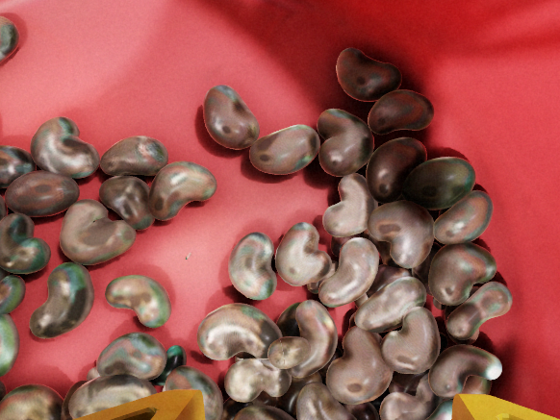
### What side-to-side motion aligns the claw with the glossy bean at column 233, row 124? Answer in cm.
It's 4.5 centimeters left.

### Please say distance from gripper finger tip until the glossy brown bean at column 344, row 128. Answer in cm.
Close to 16.7 centimeters.

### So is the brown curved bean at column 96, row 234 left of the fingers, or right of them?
left

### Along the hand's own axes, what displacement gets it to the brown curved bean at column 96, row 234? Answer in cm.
Move the gripper 10.3 centimeters left, 4.6 centimeters down and 14.6 centimeters forward.

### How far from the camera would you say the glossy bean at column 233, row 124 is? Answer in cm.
Approximately 24.9 centimeters.

